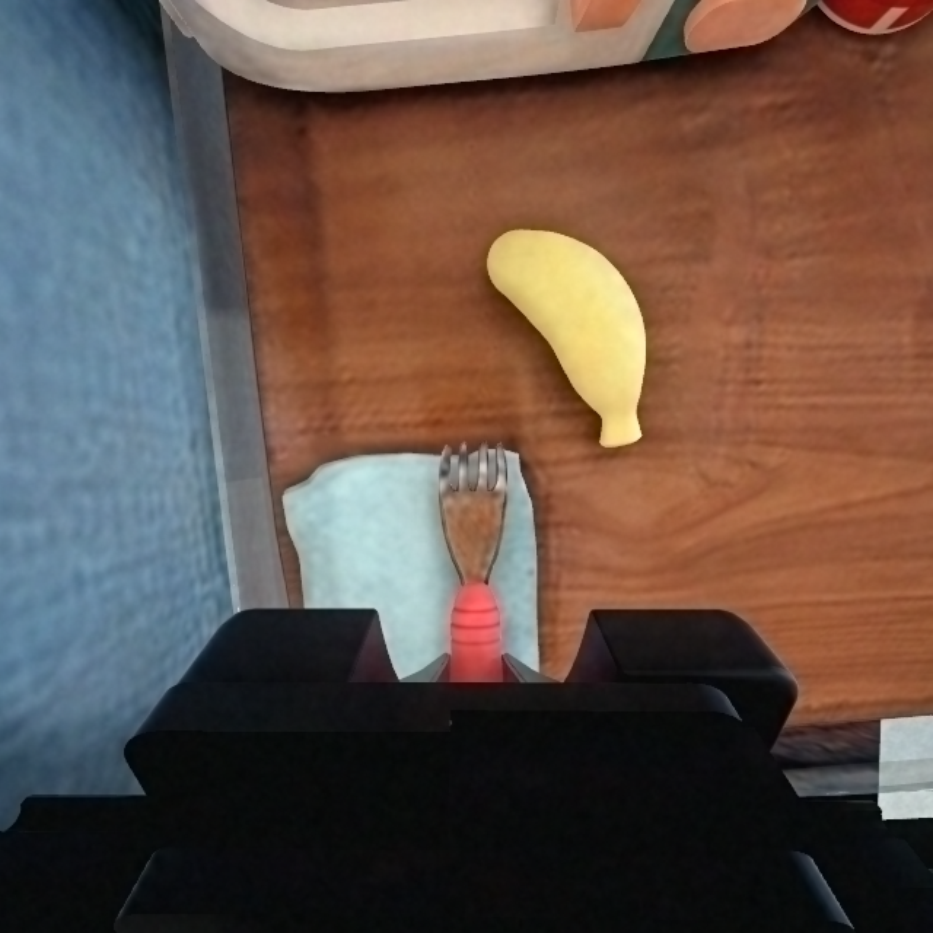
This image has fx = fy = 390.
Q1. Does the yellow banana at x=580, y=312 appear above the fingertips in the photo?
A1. Yes.

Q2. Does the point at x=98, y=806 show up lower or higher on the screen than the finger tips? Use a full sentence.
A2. The point at x=98, y=806 is lower in the picture.

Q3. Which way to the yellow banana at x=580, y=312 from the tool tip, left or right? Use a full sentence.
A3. Aligning the TCP with the yellow banana at x=580, y=312 requires a shift to the right.

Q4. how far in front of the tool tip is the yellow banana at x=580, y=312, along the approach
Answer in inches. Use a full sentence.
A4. Moving straight along its axis, the tool tip reaches the level of the yellow banana at x=580, y=312 after 1.8 inches.

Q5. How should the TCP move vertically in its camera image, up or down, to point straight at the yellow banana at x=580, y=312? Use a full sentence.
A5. To aim directly at the yellow banana at x=580, y=312, the end effector must shift, in its own camera frame, up.

